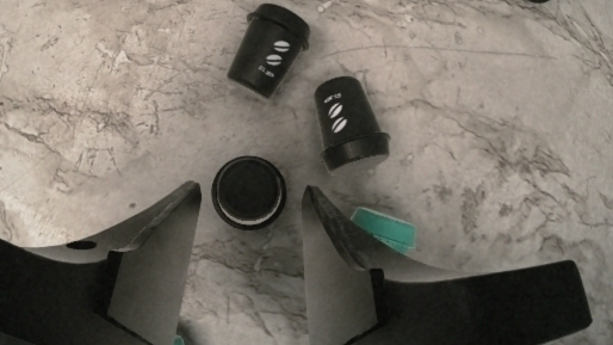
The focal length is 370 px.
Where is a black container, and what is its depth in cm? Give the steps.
Pixel: (251, 197)
Opposite edges: (249, 157), (249, 224)
Span in pixels = 224 − 157 = 67 px
Real span ≈ 2.7 cm
Distance from the camera = focal length × real span ÷ span in pixels = 370 × 2.7 ÷ 67 = 14.9 cm
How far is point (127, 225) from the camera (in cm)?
9.2
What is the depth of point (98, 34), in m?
0.20
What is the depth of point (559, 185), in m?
0.19
